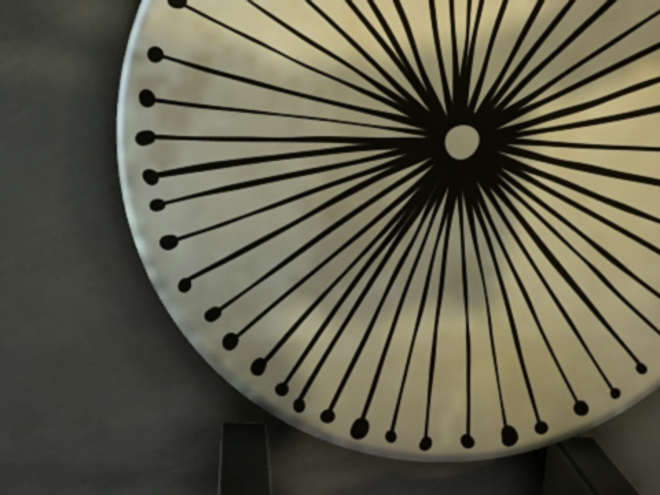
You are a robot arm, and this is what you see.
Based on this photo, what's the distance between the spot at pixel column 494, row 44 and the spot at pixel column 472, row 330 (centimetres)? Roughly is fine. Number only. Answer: 4
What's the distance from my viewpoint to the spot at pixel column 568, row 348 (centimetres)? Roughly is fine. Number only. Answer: 16
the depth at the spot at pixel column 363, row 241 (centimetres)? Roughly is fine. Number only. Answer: 15
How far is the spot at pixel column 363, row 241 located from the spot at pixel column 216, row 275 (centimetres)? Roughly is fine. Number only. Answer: 2
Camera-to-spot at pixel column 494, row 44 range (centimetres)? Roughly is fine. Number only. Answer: 15
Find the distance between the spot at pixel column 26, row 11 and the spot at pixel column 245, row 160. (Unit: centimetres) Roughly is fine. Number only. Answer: 4
